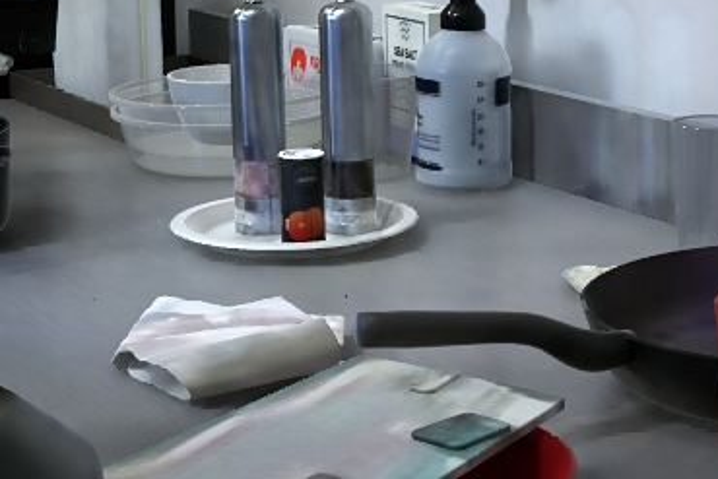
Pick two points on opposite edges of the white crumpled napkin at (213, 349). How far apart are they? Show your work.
Real span ≈ 16.5 cm
Opposite edges: (118, 349), (341, 349)
Apparent span = 341 - 118 = 223 px
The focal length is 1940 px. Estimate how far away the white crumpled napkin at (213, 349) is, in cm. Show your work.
Depth = focal length · real span / apparent span = 1940 · 16.5 / 223 = 143.5 cm
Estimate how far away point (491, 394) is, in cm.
118.9
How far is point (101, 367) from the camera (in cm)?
142.6
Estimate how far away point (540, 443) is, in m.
1.139
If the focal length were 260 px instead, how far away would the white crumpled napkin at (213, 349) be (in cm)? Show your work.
Depth = focal length · real span / apparent span = 260 · 16.5 / 223 = 19.2 cm
